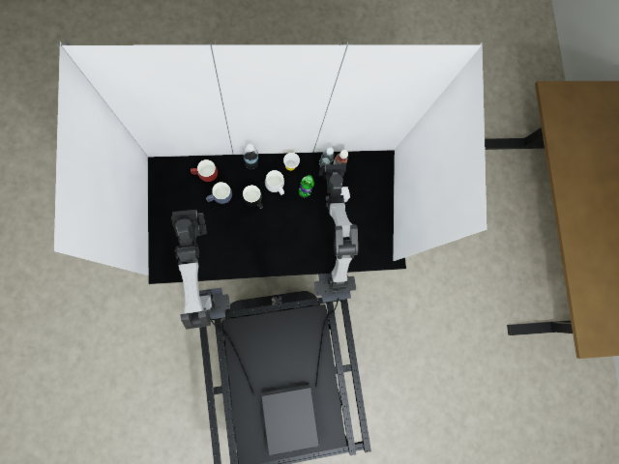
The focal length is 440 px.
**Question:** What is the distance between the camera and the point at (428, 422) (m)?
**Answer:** In this image, the depth of the point at (428, 422) is roughly 2.77 meters.

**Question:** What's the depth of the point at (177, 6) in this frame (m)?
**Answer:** The depth of the point at (177, 6) is 3.06 meters.

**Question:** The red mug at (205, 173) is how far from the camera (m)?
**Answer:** The distance from the camera to the red mug at (205, 173) comes out to 2.12 meters.

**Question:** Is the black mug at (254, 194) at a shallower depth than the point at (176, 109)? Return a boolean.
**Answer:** False

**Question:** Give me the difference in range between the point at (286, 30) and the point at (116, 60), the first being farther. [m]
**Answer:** The difference in camera distance, the point at (286, 30) minus the point at (116, 60), is 1.82 meters.

